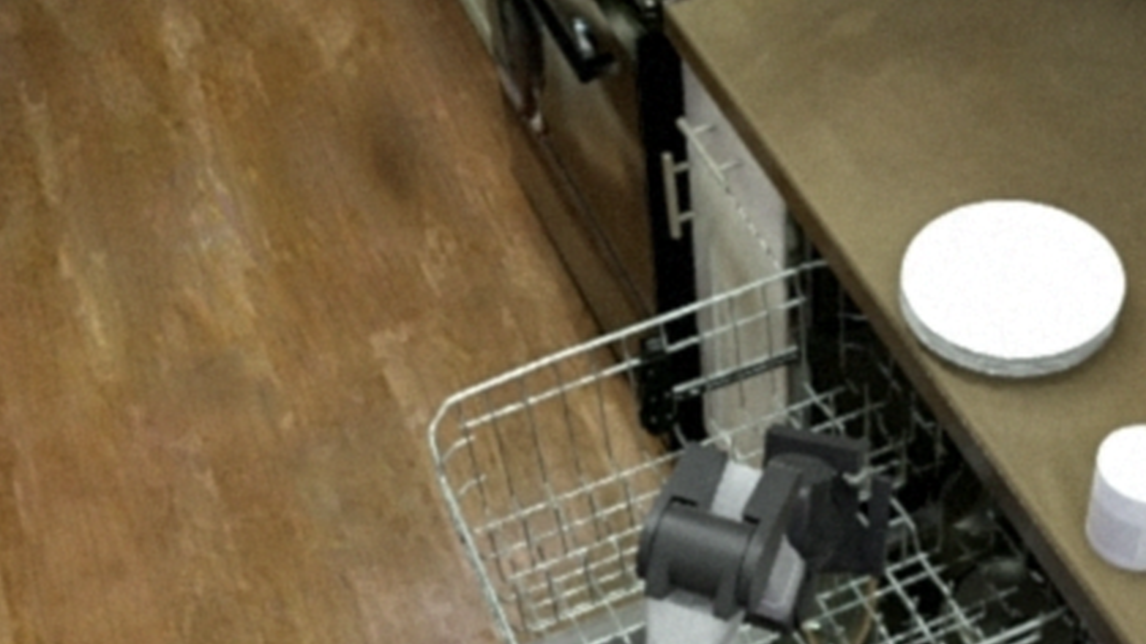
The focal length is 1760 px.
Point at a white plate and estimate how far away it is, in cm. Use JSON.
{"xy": [1065, 290], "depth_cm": 168.2}
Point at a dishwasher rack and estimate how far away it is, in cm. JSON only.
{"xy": [650, 402], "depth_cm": 201.3}
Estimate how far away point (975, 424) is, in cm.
161.7
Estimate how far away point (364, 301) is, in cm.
311.3
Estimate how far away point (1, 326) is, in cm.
317.3
